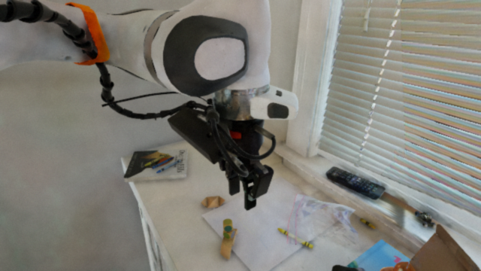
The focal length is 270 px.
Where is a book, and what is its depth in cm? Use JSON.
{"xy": [137, 167], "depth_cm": 84.3}
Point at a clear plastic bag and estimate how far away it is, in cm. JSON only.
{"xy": [322, 217], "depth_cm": 59.3}
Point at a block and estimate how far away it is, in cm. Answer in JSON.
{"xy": [217, 203], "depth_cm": 70.7}
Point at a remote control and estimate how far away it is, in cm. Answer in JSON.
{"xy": [364, 189], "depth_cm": 64.0}
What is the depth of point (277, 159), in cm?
93.7
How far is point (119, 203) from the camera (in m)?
0.999
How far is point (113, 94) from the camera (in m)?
0.843
